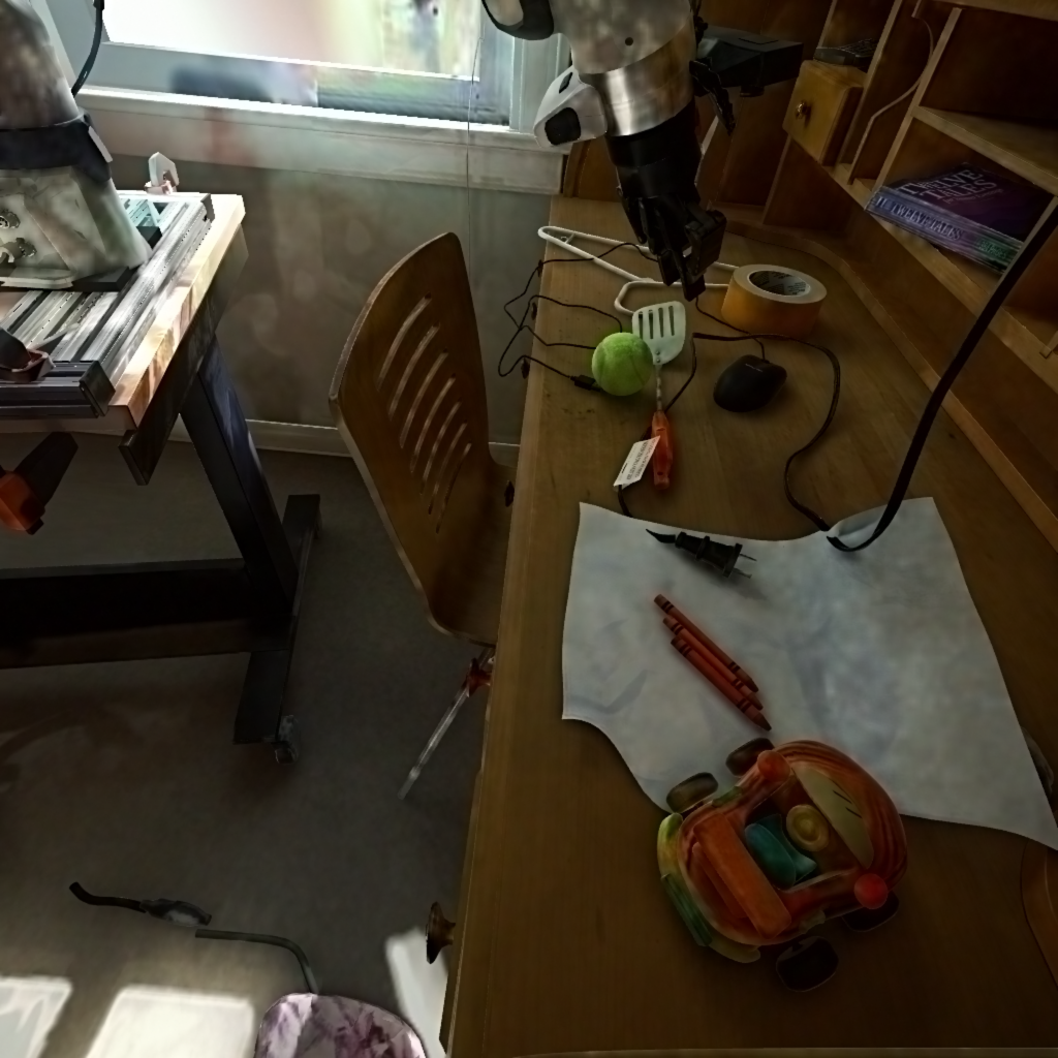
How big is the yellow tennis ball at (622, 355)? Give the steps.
Actual size ≈ 6.2 cm
Endpoints: (622, 332), (622, 395)
Size in pixels = 395 − 332 = 63 px
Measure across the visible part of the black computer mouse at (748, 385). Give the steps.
Actual size ≈ 6.3 cm
Endpoints: (721, 373), (774, 397)
Size in pixels = √((774 − 721)² + (397 − 373)²) = 58 px
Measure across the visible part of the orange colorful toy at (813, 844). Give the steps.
Actual size ≈ 11.8 cm
Endpoints: (686, 922), (890, 798)
Size in pixels = √((890 − 686)² + (922 − 798)²) = 239 px
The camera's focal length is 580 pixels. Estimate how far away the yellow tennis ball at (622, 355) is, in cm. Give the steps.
Depth = focal length × actual size / size in pixels = 580 × 6.2 / 63 = 57.1 cm
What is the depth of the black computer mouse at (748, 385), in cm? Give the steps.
Depth = focal length × actual size / size in pixels = 580 × 6.3 / 58 = 63.0 cm
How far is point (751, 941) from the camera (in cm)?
25.4
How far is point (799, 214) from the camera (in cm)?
97.5
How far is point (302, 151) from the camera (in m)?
1.107
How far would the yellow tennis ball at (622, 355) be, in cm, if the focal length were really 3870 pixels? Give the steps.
Depth = focal length × actual size / size in pixels = 3870 × 6.2 / 63 = 380.9 cm
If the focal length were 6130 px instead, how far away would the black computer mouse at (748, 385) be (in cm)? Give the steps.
Depth = focal length × actual size / size in pixels = 6130 × 6.3 / 58 = 665.8 cm
